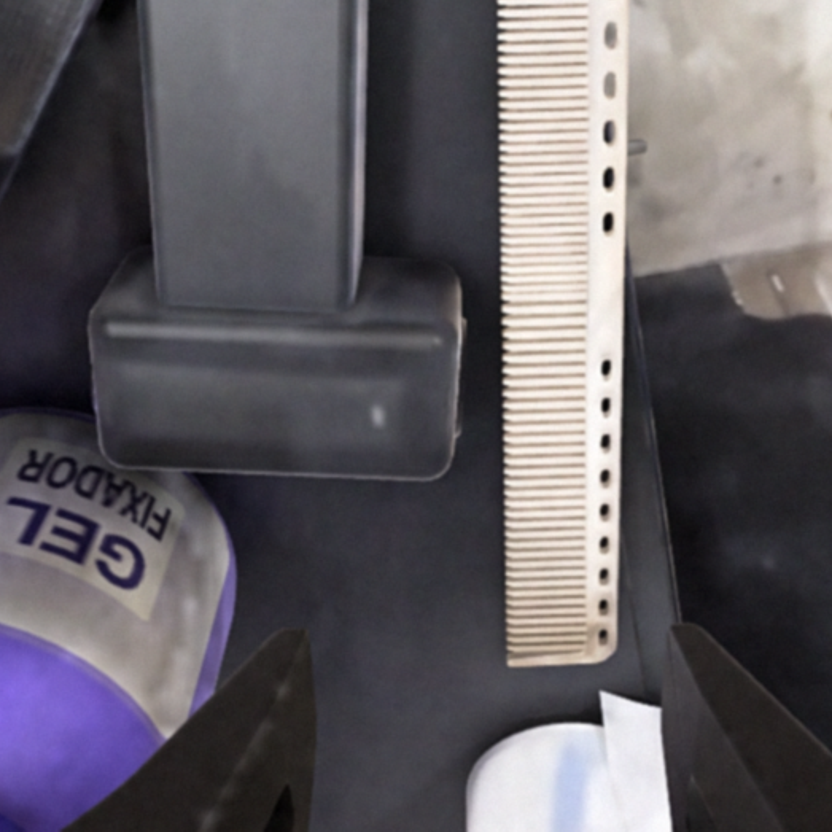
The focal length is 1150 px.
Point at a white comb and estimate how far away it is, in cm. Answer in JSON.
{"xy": [559, 559], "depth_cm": 28.7}
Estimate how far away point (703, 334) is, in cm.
102.5
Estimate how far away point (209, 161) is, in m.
0.21
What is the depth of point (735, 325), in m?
1.03
